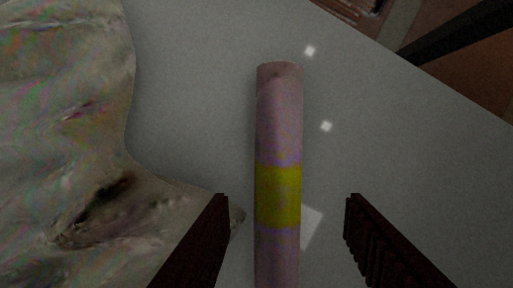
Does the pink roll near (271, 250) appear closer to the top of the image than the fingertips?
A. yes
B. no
B
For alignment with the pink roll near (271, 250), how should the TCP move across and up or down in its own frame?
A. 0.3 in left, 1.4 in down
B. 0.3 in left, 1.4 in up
A
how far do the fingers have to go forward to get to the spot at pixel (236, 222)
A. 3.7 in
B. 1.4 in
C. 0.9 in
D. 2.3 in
C
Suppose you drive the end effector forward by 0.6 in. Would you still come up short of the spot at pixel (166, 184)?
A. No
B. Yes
B
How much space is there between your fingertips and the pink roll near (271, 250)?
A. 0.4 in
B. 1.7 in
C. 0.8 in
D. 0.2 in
B
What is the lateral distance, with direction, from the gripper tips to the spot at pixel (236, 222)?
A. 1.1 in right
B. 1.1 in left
B
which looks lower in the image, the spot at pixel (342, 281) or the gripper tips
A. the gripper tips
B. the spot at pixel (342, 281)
B
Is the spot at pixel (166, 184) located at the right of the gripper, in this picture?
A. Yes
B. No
B
